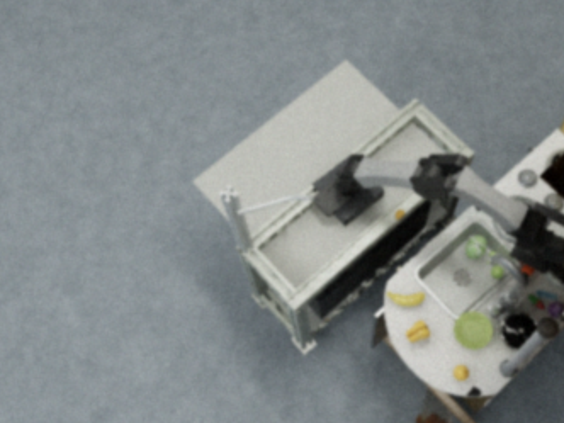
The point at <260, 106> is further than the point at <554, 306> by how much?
Roughly 3.1 feet
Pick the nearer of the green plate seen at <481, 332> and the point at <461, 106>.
The green plate seen at <481, 332>
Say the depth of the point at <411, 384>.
Roughly 8.4 feet
